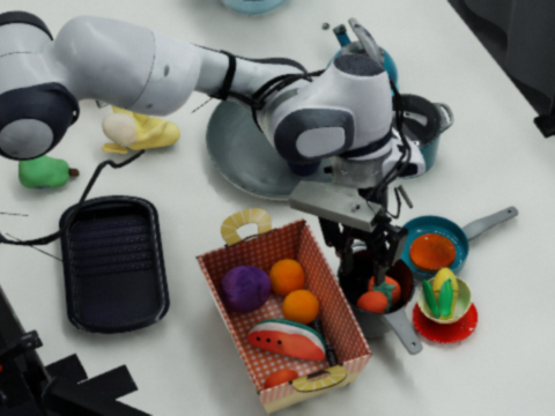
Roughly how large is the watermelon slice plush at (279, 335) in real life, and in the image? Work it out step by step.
Physical size: about 11.4 cm
Opposite edges: (252, 329), (325, 346)
Size in pixels = sqrt((325 - 252)^2 + (346 - 329)^2) = 75 px
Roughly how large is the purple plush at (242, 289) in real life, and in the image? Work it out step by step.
Physical size: about 8.0 cm
Opposite edges: (219, 289), (271, 289)
Size in pixels = 271 - 219 = 52 px
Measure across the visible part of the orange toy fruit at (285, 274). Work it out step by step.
Physical size: about 5.1 cm
Opposite edges: (282, 260), (291, 292)
Size in pixels = sqrt((291 - 282)^2 + (292 - 260)^2) = 33 px
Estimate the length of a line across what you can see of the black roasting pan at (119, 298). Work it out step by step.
Physical size: about 15.4 cm
Opposite edges: (63, 270), (164, 258)
Size in pixels = sqrt((164 - 63)^2 + (270 - 258)^2) = 102 px
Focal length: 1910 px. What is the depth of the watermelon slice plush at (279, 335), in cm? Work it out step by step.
Distance from the camera = focal length * physical size / size in pixels = 1910 * 11.4 / 75 = 290.3 cm
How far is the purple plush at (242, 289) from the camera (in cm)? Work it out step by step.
Distance from the camera = focal length * physical size / size in pixels = 1910 * 8.0 / 52 = 293.8 cm
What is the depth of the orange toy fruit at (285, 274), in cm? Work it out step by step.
Distance from the camera = focal length * physical size / size in pixels = 1910 * 5.1 / 33 = 295.2 cm
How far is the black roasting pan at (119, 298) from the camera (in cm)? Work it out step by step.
Distance from the camera = focal length * physical size / size in pixels = 1910 * 15.4 / 102 = 288.4 cm
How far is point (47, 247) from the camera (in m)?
2.982
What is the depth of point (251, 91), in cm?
264.5
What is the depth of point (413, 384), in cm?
283.4
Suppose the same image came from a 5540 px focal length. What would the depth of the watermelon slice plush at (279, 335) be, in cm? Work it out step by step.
Distance from the camera = focal length * physical size / size in pixels = 5540 * 11.4 / 75 = 842.1 cm
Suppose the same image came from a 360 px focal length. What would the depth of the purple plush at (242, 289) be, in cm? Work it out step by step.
Distance from the camera = focal length * physical size / size in pixels = 360 * 8.0 / 52 = 55.4 cm
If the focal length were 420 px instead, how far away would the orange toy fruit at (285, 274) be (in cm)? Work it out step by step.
Distance from the camera = focal length * physical size / size in pixels = 420 * 5.1 / 33 = 64.9 cm
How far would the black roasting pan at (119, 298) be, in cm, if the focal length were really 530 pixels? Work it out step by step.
Distance from the camera = focal length * physical size / size in pixels = 530 * 15.4 / 102 = 80.0 cm
